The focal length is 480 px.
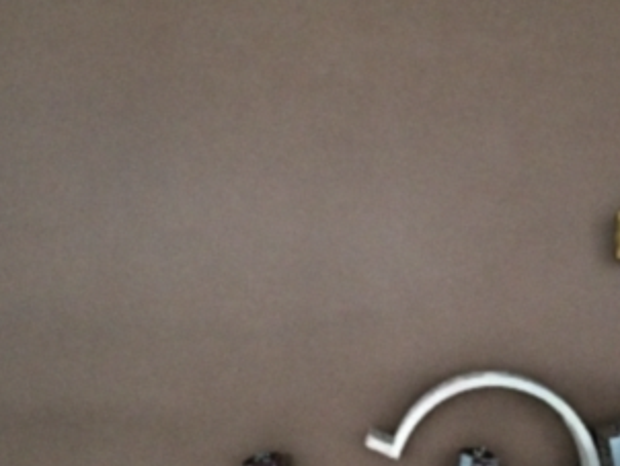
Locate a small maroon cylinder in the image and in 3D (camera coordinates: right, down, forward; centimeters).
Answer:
(473,464), at (11.9, 17.0, 31.9)

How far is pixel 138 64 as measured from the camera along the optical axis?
0.45m

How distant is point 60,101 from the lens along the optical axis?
456mm

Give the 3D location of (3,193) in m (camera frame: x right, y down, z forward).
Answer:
(-0.232, -0.025, 0.453)

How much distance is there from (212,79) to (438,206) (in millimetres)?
210

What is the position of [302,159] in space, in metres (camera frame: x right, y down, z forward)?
(0.001, -0.057, 0.408)

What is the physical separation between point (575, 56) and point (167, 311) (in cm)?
38.9

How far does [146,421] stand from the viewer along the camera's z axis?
15.86 inches

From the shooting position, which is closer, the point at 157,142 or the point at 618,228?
the point at 618,228

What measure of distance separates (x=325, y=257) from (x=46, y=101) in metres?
0.26

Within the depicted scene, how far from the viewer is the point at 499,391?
0.35m

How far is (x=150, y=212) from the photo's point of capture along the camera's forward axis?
427 mm

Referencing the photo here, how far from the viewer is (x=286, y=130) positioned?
1.360 ft

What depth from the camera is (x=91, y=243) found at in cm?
43.3

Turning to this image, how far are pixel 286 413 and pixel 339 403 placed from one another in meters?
0.04

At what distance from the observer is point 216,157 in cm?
42.3
